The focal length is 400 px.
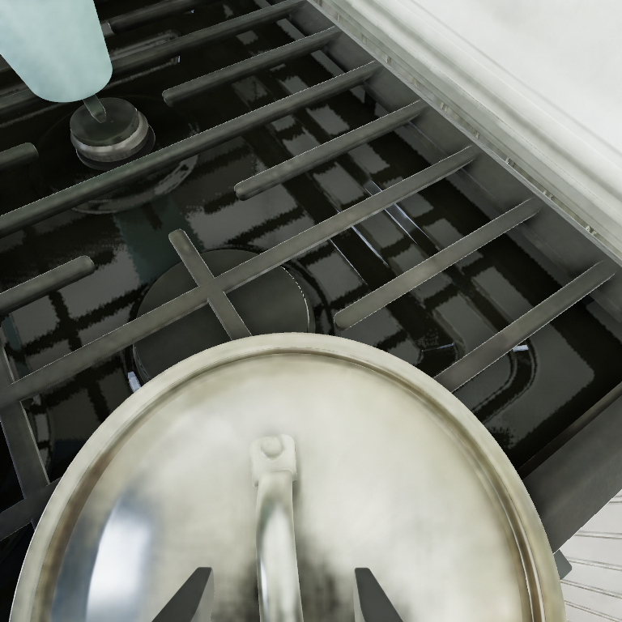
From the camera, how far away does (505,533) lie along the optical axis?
0.516ft

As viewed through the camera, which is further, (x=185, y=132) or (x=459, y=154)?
(x=185, y=132)

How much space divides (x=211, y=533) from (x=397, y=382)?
0.10 metres

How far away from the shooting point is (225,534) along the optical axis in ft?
0.47

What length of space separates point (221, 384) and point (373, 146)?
209mm

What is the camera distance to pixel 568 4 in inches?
10.08

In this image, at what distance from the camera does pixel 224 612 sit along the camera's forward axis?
0.13 meters

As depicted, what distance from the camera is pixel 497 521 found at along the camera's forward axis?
15.9 centimetres

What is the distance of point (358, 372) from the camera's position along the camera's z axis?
0.610ft

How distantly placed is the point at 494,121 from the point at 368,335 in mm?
218

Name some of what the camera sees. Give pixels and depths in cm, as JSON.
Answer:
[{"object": "stove grate", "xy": [560, 232], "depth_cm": 22.7}]

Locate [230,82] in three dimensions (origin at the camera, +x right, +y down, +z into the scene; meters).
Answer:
(-0.058, -0.165, 0.291)

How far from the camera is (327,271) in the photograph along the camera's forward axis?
0.28 m

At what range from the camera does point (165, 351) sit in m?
0.23

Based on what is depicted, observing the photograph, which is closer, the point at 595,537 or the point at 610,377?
the point at 610,377

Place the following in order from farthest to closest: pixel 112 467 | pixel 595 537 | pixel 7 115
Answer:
pixel 595 537 → pixel 7 115 → pixel 112 467

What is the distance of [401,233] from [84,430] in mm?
229

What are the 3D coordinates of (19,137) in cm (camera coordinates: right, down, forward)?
(-24.8, -14.8, 34.3)
